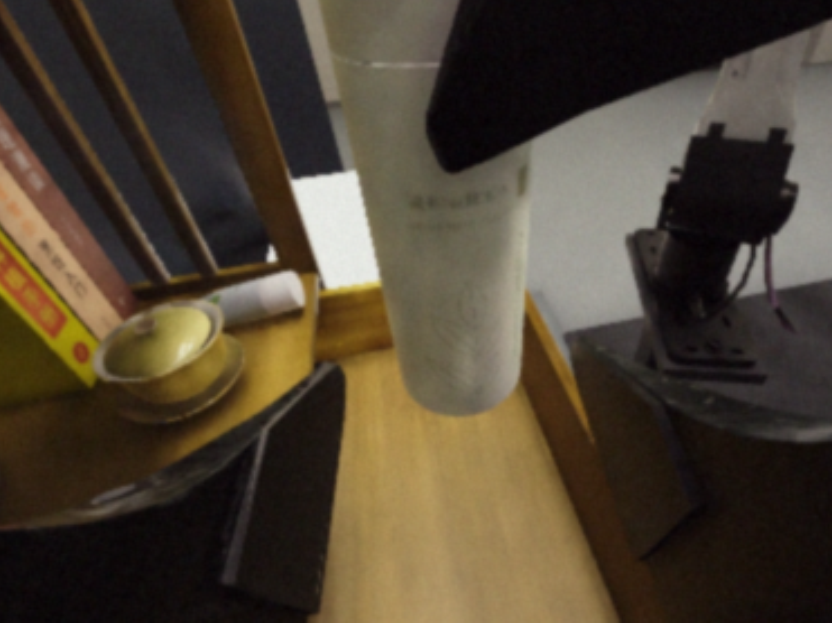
Which way is the lidded tea cup at (155,386) from the fingertips, left or right, and how far? In millimeters, please. Maybe 211 mm to the left.
Checking: how far is the lidded tea cup at (155,386) from my camera right now? In millimeters, please. I'd say 316 mm.
Operator question: is the brown book at (52,200) to the gripper's left in this view? yes
Is the spot at pixel (712,377) left or right of the gripper, and by how much? In millimeters, please. That's 216 mm to the right.
Tell me how far into the scene the spot at pixel (712,377) sits, measured from the camera. In millimeters, please. Maybe 363 mm.
How deep is the brown book at (52,200) relative to the fingertips, in the gripper's pointing direction? In millimeters, please. Still 261 mm.
